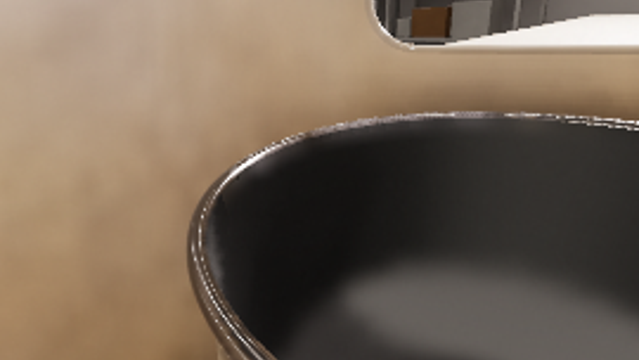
[INFO] pixel 545,48 distance from viewpoint: 97 mm.
[INFO] measured distance pixel 306,223 to pixel 185,223: 47 mm.
[INFO] larger camera distance pixel 439,304 or pixel 611,157: Pixel 439,304.
[INFO] pixel 306,223 depth from viewpoint: 86 mm.
[INFO] pixel 488,228 depth from viewpoint: 100 mm.
[INFO] deeper of pixel 185,223 and pixel 95,240: Pixel 185,223.
